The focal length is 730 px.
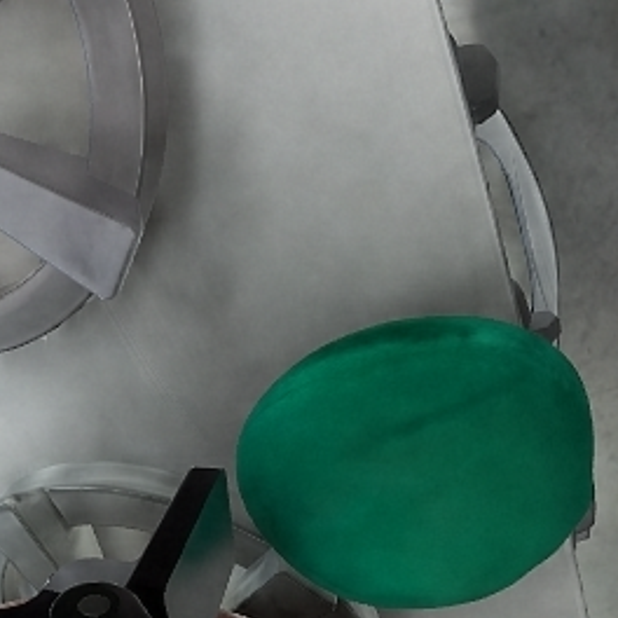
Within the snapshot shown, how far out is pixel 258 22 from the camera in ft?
0.46

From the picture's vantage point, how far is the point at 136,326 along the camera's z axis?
174mm

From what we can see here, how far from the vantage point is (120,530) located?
0.20m

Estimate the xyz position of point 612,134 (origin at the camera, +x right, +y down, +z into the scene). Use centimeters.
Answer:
(24.8, -13.8, 54.6)

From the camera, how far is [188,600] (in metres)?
0.10

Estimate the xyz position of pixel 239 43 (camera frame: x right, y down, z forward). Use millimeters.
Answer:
(-15, -54, 144)

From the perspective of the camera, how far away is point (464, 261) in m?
0.16

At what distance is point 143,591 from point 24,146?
98mm

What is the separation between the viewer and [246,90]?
0.15 metres

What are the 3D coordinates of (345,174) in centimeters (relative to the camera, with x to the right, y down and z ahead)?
(0.8, -2.8, 15.2)

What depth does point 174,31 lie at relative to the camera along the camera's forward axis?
0.475 ft

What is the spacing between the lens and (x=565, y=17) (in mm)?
515

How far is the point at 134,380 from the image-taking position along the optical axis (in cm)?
18.1
